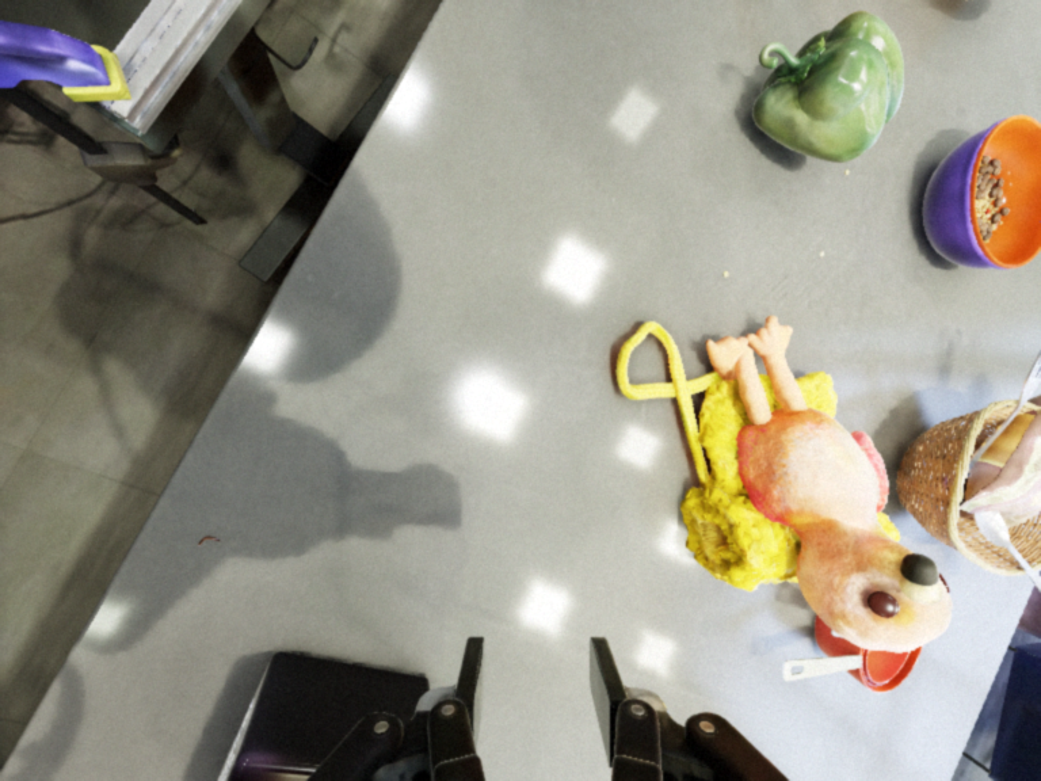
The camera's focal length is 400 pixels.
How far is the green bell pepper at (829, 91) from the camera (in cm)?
29.1
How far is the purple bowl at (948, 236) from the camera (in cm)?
36.8
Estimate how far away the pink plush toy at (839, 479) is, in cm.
28.3
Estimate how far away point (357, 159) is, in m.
0.249
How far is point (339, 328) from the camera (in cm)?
25.5
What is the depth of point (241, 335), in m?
1.018
